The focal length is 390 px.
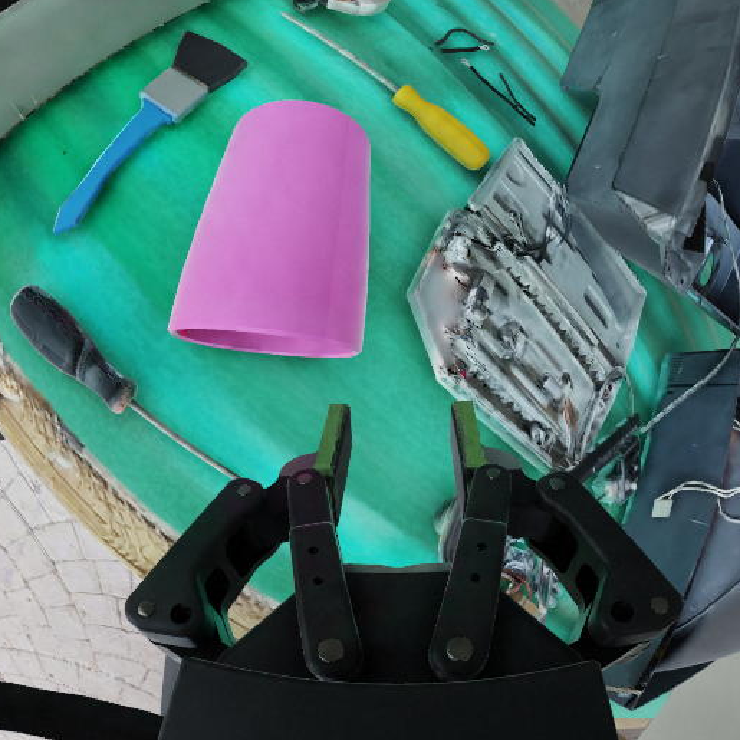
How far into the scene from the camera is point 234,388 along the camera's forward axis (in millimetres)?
257

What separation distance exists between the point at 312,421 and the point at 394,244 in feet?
0.485

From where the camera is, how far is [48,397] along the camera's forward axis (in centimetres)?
20.8

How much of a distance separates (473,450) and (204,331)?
0.577 ft

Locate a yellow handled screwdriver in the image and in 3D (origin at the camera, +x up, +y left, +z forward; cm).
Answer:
(454,137), at (20.1, -7.1, 29.2)

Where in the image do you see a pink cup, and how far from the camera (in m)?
(302, 262), 0.168 m

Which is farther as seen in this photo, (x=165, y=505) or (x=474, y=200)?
(x=474, y=200)

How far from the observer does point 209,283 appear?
0.161 metres

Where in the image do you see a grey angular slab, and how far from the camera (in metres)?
(548, 345), 0.324 metres

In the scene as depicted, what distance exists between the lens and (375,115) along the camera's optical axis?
0.293 m

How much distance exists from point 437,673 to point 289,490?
0.221ft

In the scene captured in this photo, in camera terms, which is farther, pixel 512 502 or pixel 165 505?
pixel 165 505

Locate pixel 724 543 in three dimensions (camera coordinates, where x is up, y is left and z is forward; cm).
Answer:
(-19.7, -37.7, 27.1)

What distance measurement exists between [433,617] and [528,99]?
512 mm

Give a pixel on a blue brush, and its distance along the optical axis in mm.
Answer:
(214,68), 235 mm

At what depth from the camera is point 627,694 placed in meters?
0.256

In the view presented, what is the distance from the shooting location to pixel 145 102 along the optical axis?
0.217 metres

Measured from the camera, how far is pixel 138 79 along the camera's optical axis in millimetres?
224

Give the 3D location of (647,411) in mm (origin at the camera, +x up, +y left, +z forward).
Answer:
(-60, -363, 426)

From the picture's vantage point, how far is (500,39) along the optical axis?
0.371 m

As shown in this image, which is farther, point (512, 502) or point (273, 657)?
point (512, 502)
